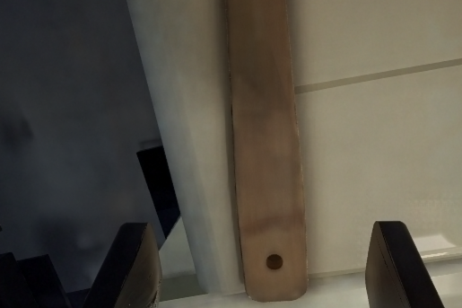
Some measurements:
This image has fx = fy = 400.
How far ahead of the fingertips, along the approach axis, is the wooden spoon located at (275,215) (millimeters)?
around 49 mm
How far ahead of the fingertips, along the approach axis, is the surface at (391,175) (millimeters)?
around 61 mm
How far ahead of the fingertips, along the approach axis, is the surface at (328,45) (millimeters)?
around 76 mm
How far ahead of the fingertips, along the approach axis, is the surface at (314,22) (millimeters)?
around 78 mm
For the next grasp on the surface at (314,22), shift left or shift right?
right
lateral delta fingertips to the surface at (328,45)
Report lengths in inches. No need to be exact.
right: 1 in
